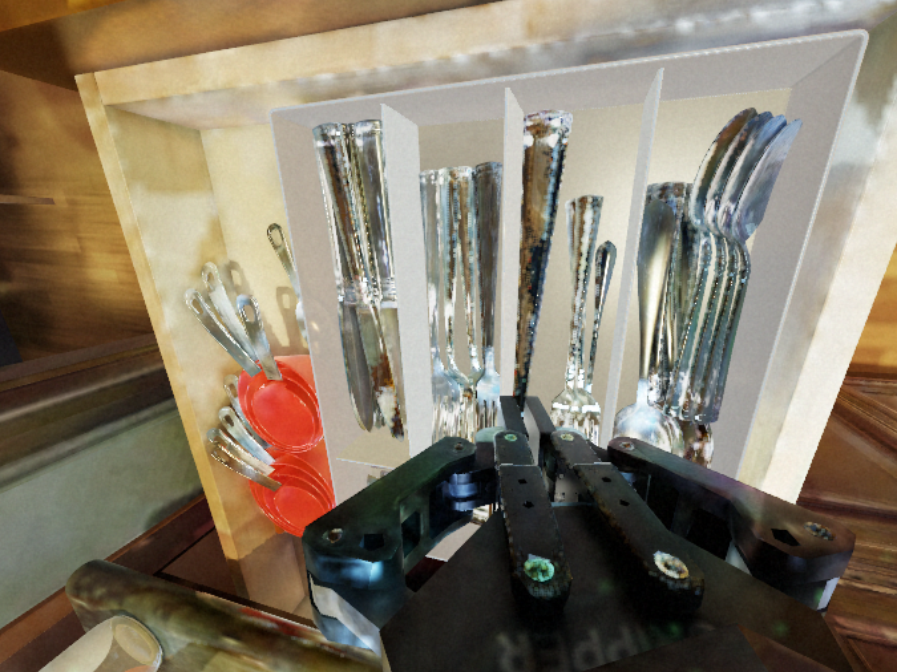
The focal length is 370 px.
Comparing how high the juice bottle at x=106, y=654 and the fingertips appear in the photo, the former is lower.
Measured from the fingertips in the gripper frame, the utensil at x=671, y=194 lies 9.0 cm right, 10.0 cm up and 6.5 cm forward.
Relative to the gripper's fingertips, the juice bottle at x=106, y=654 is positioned 26.9 cm left, 19.0 cm down and 2.4 cm forward.
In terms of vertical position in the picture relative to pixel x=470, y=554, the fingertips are further up.
